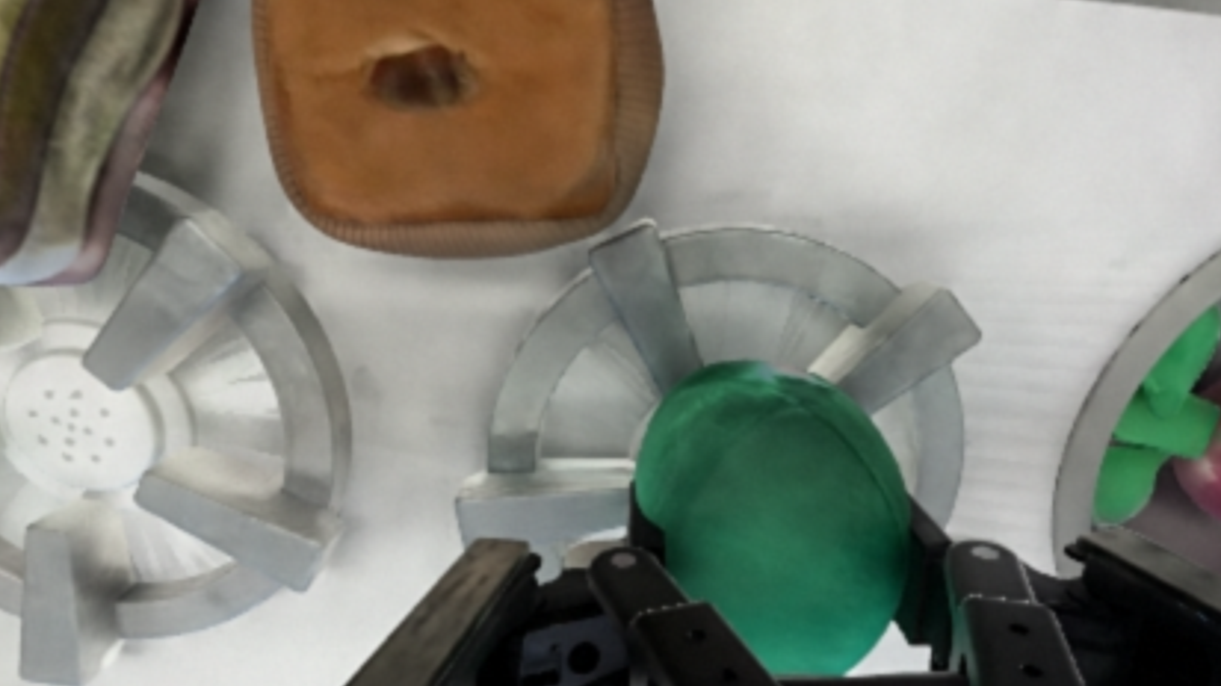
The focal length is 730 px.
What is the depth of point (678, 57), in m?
0.17
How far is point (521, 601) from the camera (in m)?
0.11
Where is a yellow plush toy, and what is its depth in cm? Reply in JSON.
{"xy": [4, 78], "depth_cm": 12.7}
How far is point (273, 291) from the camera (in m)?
0.18
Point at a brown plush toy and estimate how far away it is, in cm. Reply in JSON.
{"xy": [498, 1], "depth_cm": 11.8}
